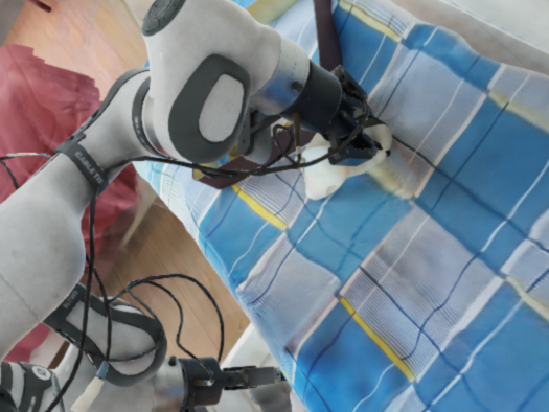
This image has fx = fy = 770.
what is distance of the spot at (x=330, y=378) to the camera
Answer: About 965 millimetres
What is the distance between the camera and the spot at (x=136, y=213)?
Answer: About 1981 millimetres
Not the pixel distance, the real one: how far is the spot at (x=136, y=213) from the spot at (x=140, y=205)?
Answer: About 25 millimetres
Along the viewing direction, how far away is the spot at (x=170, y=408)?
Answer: About 1123 millimetres
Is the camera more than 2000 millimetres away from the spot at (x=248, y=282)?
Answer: No
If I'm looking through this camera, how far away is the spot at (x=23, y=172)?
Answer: About 1773 millimetres
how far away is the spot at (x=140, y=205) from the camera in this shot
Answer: About 1974 millimetres
